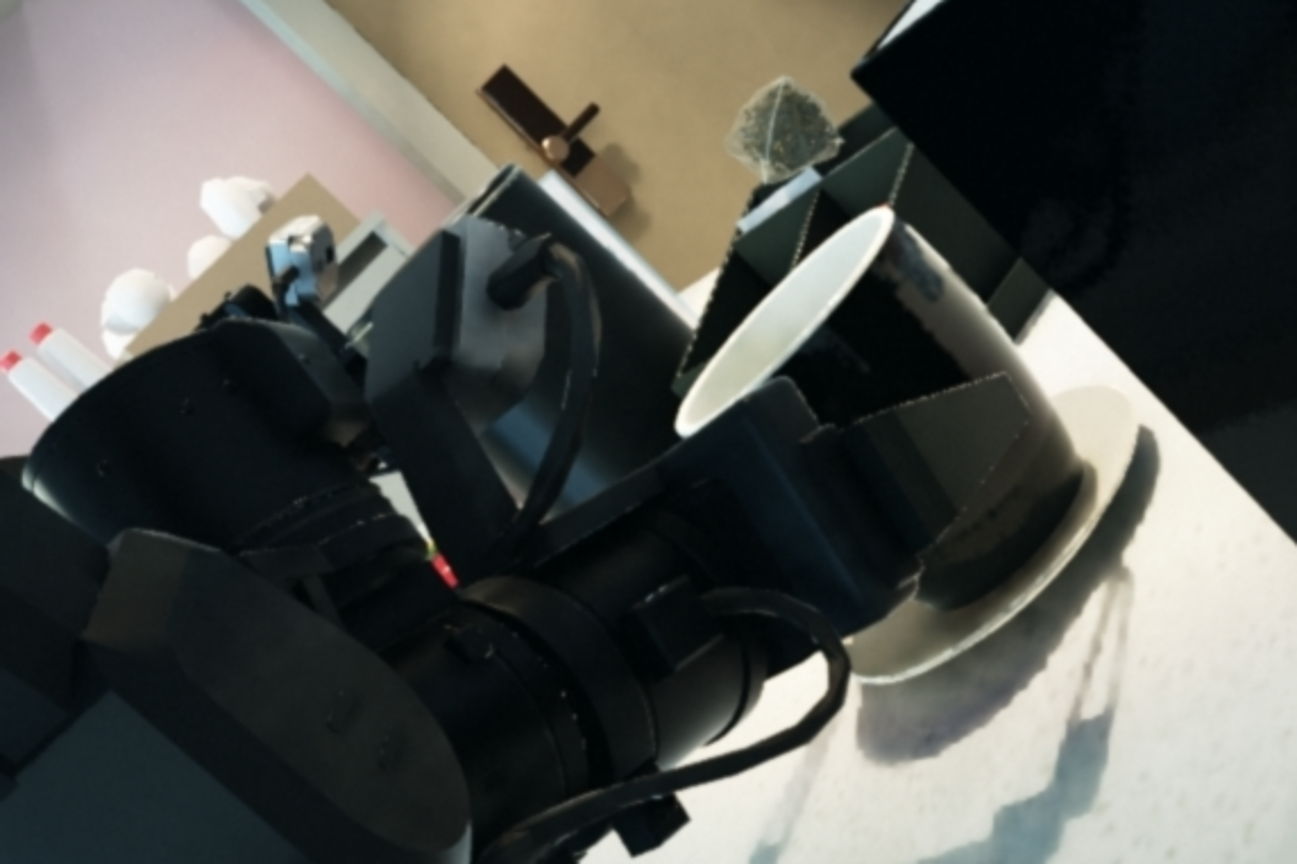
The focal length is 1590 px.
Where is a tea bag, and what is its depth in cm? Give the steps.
Pixel: (790, 134)
Endpoints: (749, 169), (820, 98)
Apparent size = √((820 - 749)² + (169 - 98)²) = 100 px
Physical size ≈ 4.3 cm
Distance from the camera = focal length × physical size / apparent size = 1590 × 4.3 / 100 = 68.4 cm
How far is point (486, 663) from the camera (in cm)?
31.3
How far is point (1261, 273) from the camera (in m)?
0.28
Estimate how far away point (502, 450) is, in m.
0.77
